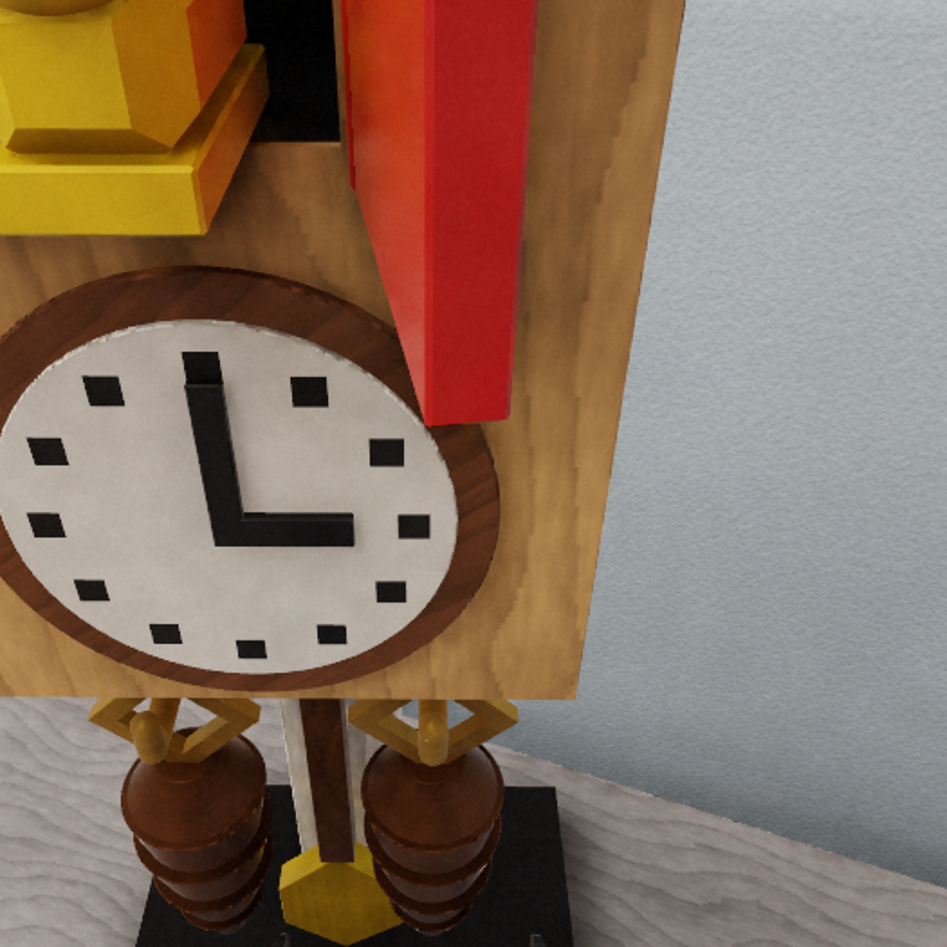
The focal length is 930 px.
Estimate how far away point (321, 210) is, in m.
0.069
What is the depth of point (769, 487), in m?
0.329
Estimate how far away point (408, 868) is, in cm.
14.7
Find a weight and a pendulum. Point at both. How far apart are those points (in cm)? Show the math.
Weight: pixel (439, 834), depth ~ 14.0 cm
Pendulum: pixel (361, 910), depth ~ 20.1 cm
Gap in the image plane ~ 4.2 cm
Depth gap = 20.1 - 14.0 = 6.1 cm
Straight-line distance = sqrt(gap in the image plane**2 + depth gap**2) = sqrt(4.2**2 + 6.1**2) = 7.4 cm
